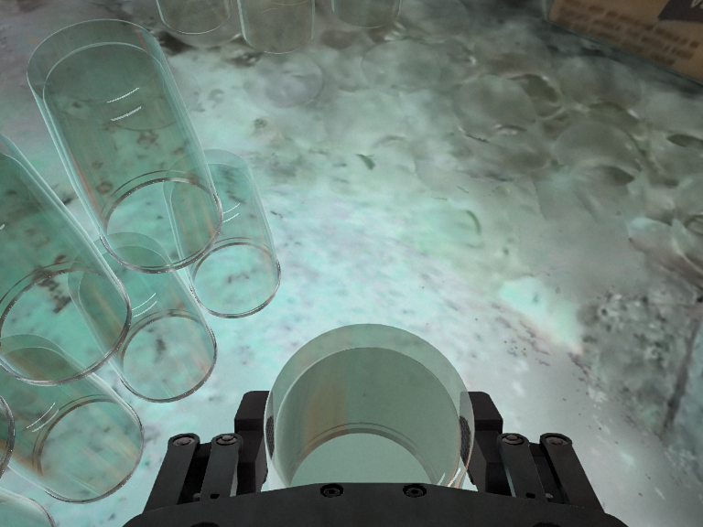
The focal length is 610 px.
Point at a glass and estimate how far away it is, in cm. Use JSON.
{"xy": [91, 98], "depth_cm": 22.6}
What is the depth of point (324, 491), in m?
0.118
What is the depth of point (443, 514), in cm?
11.0
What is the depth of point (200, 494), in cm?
12.4
